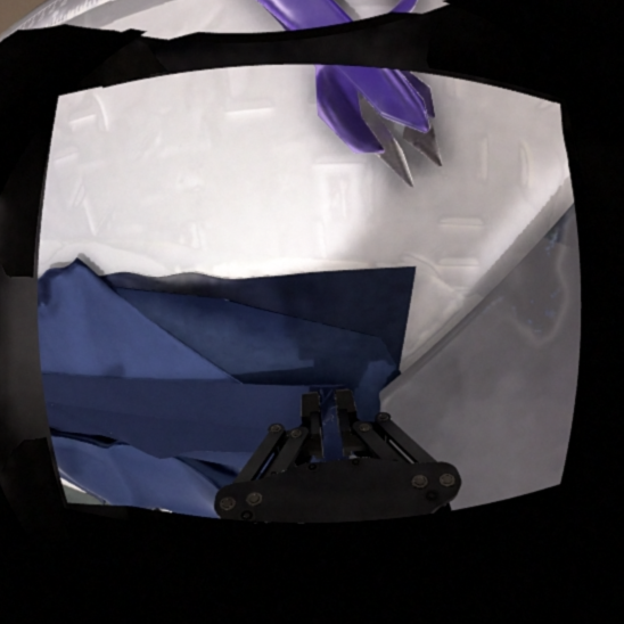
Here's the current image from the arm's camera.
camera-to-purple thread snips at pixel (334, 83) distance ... 11 cm
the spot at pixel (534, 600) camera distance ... 1 cm
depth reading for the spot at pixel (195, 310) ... 18 cm
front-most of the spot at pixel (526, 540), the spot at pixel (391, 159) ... the spot at pixel (526, 540)
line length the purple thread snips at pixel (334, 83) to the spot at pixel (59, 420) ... 34 cm
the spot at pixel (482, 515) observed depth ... 2 cm
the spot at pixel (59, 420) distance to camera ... 25 cm
